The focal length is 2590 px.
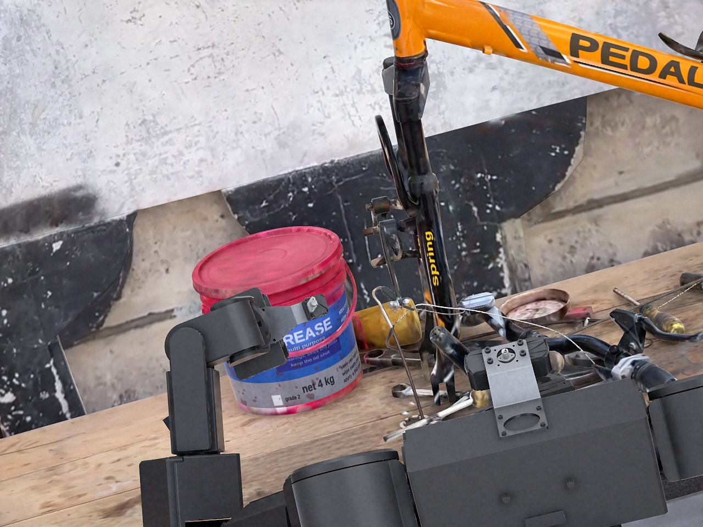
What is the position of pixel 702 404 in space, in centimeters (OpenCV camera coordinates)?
(37.1, 15.0, 273.6)

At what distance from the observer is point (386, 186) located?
3.72 meters

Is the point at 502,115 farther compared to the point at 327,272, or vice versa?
the point at 502,115

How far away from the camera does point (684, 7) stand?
369.1 cm

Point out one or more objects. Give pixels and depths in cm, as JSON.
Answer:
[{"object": "black suspension fork", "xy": [436, 274], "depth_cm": 332.7}, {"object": "red bucket lid", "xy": [272, 268], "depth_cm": 347.8}]

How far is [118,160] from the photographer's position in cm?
365.2

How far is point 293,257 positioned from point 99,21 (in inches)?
17.11

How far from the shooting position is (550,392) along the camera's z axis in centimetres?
308.8

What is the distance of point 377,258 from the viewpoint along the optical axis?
3326 millimetres

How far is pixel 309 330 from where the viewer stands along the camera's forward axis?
3.47 metres

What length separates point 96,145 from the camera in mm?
3641

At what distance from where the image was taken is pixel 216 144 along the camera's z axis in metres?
3.66

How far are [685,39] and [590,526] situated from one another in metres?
1.14

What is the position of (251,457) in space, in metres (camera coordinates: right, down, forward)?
(-0.132, 0.257, 3.422)

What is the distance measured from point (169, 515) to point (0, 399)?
0.75m

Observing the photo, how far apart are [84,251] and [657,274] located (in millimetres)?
815

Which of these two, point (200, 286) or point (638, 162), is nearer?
point (200, 286)

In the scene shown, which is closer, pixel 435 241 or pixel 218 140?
pixel 435 241
